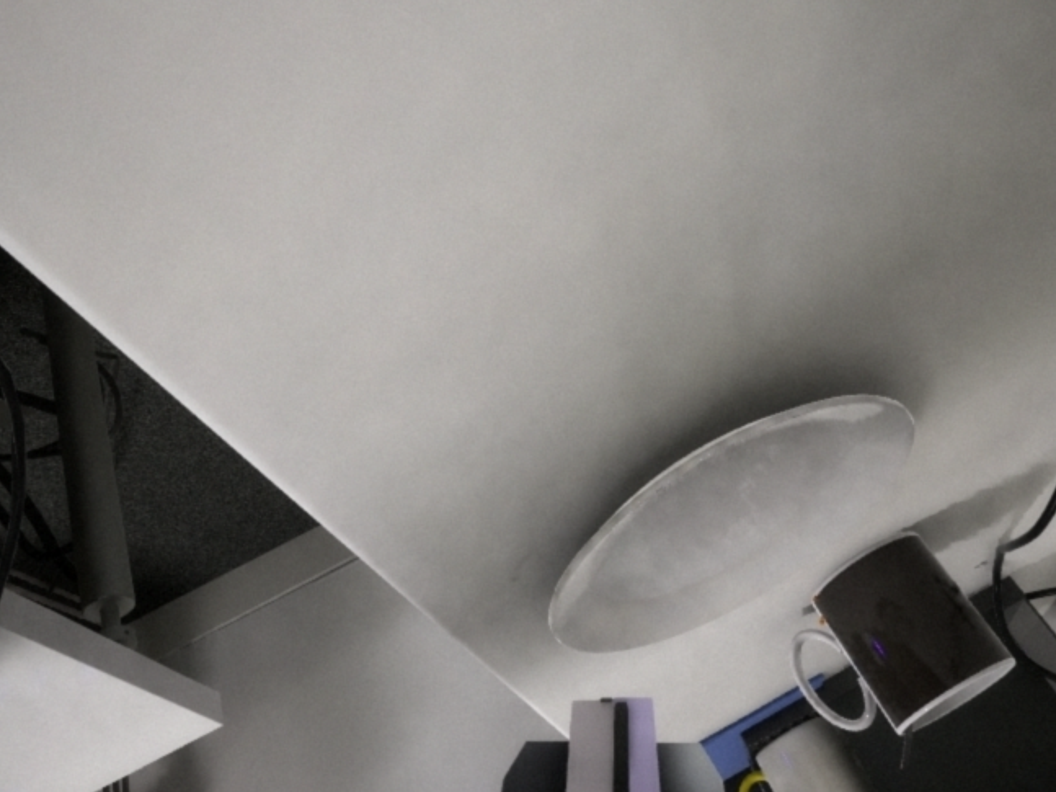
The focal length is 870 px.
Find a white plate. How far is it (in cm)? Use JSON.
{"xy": [732, 484], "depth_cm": 38.9}
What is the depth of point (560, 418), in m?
0.29
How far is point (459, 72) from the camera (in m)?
0.18
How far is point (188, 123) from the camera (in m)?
0.16
